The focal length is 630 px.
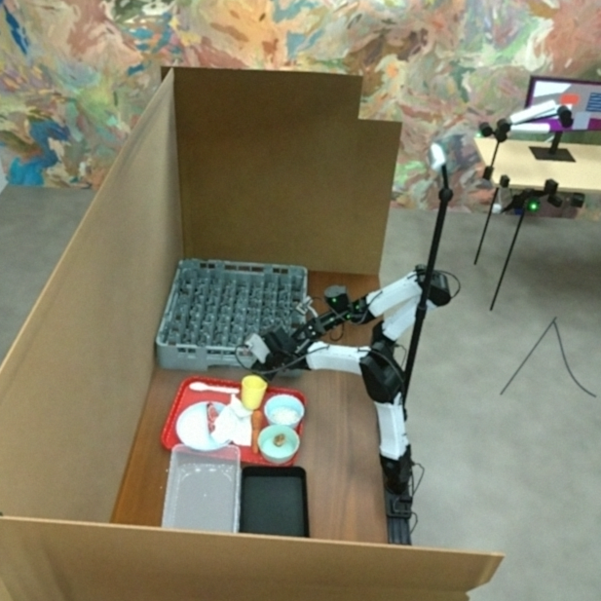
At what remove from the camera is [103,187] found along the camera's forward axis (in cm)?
143.4

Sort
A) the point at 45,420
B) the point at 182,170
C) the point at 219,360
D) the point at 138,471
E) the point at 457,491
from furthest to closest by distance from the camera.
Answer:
the point at 457,491, the point at 182,170, the point at 219,360, the point at 138,471, the point at 45,420

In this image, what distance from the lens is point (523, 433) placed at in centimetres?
301.2

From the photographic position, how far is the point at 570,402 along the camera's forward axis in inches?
125.57

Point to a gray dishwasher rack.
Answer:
(206,360)

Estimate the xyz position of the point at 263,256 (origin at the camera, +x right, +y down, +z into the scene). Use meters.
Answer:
(-0.151, -0.179, 2.588)

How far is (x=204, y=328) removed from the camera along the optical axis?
2.27 m

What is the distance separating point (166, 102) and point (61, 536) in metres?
1.50

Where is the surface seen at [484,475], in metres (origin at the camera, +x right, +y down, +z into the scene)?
(0.815, 0.776, 2.812)

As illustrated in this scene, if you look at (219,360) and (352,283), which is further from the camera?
(352,283)

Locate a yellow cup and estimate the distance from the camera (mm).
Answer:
(248, 394), 1966 mm

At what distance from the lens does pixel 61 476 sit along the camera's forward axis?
50.76 inches

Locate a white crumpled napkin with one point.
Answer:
(231, 420)

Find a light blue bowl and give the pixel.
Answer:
[275,401]

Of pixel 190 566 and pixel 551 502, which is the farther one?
pixel 551 502

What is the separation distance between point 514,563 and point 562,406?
95.6 cm

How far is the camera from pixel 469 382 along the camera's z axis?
3254mm

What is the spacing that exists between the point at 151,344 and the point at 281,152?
82.6 centimetres

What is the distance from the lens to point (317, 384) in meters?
2.13

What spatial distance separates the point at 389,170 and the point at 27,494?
166.8cm

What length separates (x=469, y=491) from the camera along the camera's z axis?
2743 mm
